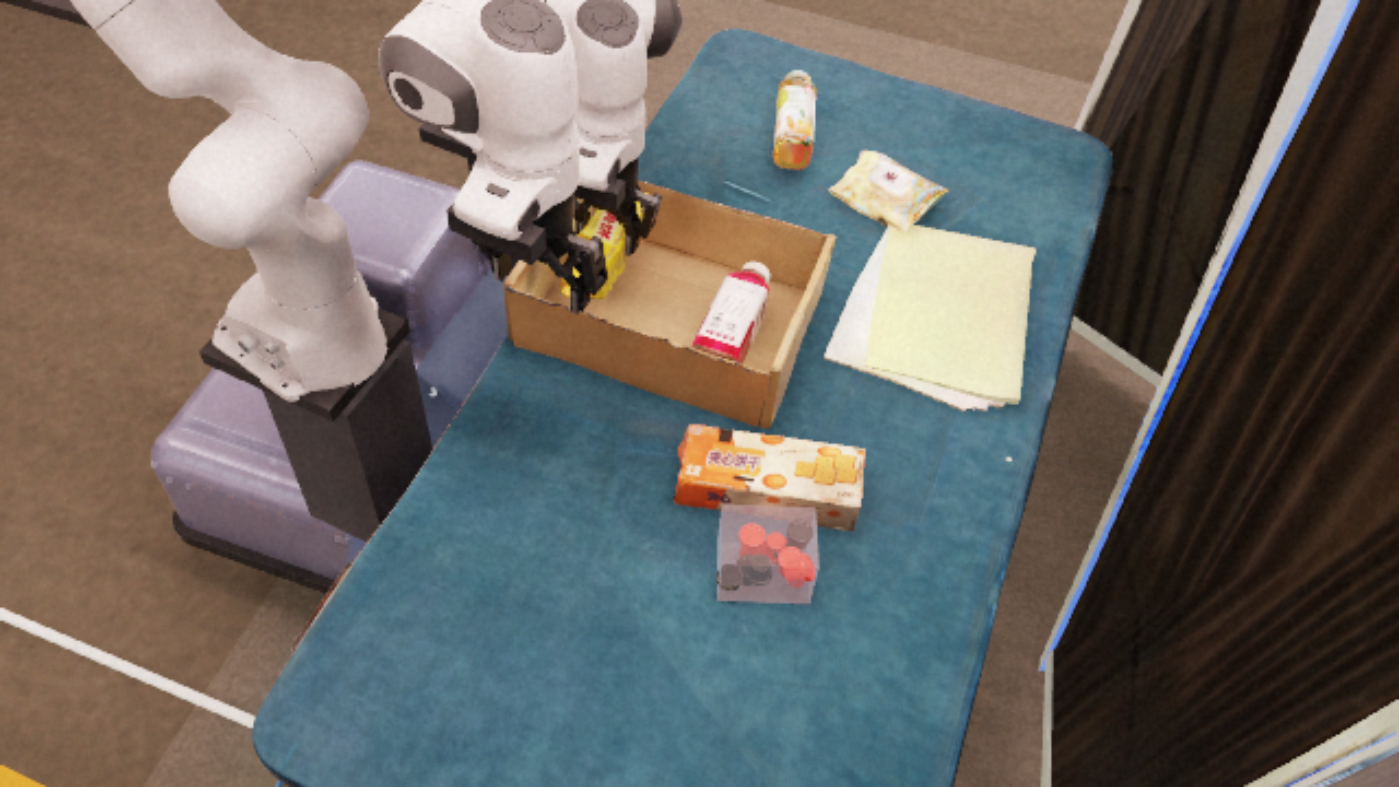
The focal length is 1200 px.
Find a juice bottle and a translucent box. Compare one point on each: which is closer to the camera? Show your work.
Juice bottle: pixel (724, 337), depth ≈ 154.1 cm
Translucent box: pixel (788, 554), depth ≈ 132.9 cm
Depths: 132.9 < 154.1
Closer: translucent box
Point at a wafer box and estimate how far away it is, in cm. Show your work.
Location: (707, 457)
Edges: (680, 463), (861, 490)
Apparent size = sqrt((861 - 680)^2 + (490 - 463)^2) = 183 px
Actual size ≈ 21.8 cm
Depth = focal length * actual size / apparent size = 1200 * 21.8 / 183 = 143.0 cm
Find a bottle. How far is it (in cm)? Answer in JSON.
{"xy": [788, 103], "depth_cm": 184.2}
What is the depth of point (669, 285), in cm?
167.8
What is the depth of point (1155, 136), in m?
2.053
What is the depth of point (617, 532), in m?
1.433
